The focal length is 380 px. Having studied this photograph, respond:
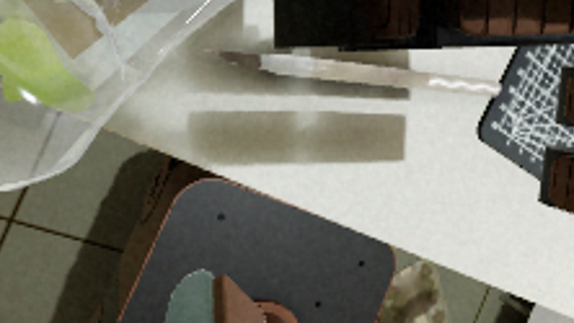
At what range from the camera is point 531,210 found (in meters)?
0.23

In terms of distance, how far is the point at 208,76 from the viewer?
0.470 feet

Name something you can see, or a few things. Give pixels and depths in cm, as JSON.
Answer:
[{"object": "silver craft knife", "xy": [285, 65], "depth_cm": 14.6}]

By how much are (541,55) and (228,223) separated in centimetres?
52.1

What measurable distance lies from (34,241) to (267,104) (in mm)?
846

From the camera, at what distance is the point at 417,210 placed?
19.9cm

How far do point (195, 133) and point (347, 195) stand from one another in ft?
0.25

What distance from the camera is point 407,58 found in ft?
0.58

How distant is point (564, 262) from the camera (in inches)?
9.86

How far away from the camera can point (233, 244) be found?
658mm

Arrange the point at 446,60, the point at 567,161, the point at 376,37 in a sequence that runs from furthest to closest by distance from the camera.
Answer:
the point at 446,60, the point at 567,161, the point at 376,37

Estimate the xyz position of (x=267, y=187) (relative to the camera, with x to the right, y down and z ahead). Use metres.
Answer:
(-0.011, 0.008, 0.164)

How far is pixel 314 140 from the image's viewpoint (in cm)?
16.8

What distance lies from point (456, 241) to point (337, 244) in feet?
1.76

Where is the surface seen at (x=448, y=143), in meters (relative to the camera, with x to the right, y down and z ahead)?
(0.076, -0.012, 0.197)

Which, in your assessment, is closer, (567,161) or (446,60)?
(567,161)

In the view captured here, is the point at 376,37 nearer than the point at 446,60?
Yes

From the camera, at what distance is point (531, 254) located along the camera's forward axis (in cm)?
23.8
